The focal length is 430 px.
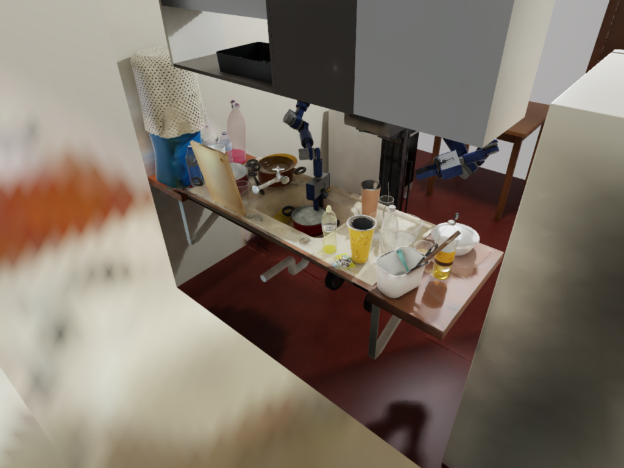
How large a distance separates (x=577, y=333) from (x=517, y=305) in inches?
6.45

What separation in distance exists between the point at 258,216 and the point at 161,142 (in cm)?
65.7

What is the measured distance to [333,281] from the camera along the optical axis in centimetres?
279.7

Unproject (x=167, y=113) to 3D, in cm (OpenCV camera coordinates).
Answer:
(-69.4, -58.3, 207.6)

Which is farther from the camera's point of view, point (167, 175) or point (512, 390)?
point (167, 175)

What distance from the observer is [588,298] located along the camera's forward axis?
3.674ft

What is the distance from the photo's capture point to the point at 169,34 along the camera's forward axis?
1727 millimetres

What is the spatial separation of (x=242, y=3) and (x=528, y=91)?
0.900 metres

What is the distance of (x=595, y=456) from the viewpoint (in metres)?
1.339

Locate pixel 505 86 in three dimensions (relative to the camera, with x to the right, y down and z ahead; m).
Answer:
(0.453, -0.346, 1.008)

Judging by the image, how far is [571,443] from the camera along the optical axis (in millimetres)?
1378

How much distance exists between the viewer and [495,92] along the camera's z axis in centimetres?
97.5

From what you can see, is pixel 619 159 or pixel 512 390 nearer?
pixel 619 159

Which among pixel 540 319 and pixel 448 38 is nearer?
pixel 448 38

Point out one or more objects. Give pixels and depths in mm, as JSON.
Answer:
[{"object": "polka dot covered container", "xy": [159, 92], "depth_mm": 2025}, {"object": "clear plastic bottle", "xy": [329, 222], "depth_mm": 1710}, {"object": "wooden cutting board", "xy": [217, 185], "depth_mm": 2059}]

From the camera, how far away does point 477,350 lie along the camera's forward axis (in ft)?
4.797

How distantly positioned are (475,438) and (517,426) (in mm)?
231

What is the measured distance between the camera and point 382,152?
2.475 metres
